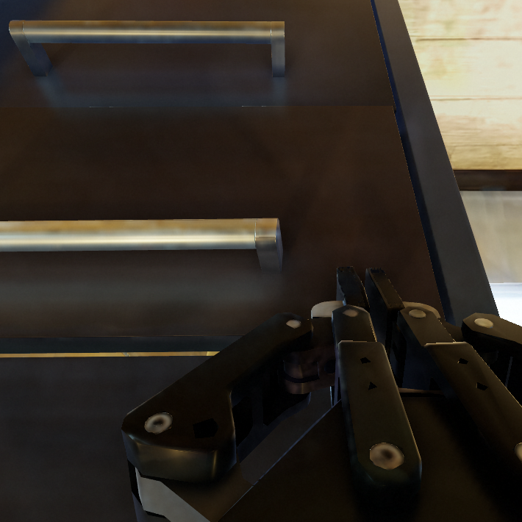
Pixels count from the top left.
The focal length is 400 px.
[request] Which one's closer to my fingers, the drawer at pixel (237, 16) or the spot at (170, 131)?
[reply] spot at (170, 131)
[request] The spot at (254, 142) right of the gripper?
[reply] no
[request] Is it an upward or downward move in the gripper's image to point at the spot at (396, 99)?
[reply] up
[request] What's the approach distance from the fingertips to the spot at (396, 99) in inches? Round it. Leave out the unit.
[reply] 5
[request] What vertical correction in the tool frame aligns the tool tip with the spot at (254, 142) in inches? Round it. Leave out the unit. Count up as positive.
[reply] +2
[request] For alignment with the spot at (396, 99), would you move the gripper left or right?
[reply] right
